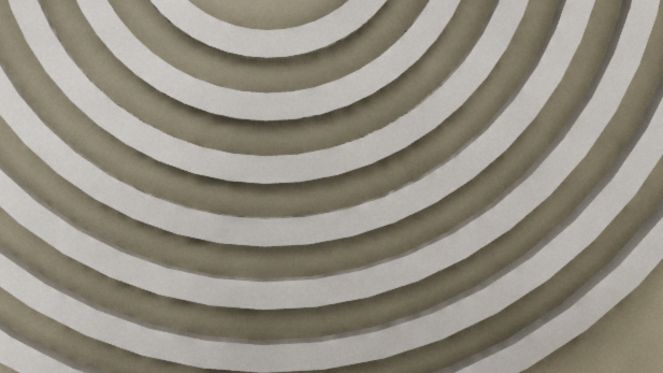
Distance from camera to point (470,299): does it exceed 20 cm? Write 1 for yes and 0 for no. 0
I'm checking: point (616,320) further than 3.3 cm from the camera? Write 1 for yes and 0 for no. 1
Give the depth of point (588,19) relative to the camera. Round it. 7 cm.
what is distance of point (472,14) to the camera
Round it. 8 cm.
How far apart, point to point, are point (472,14) and point (616,320)? Round it. 3 cm.
Could you work out the distance between point (498,102) and point (470,299)? Round it. 2 cm.
What's the range from the camera to point (498,102)? Round it. 8 cm.
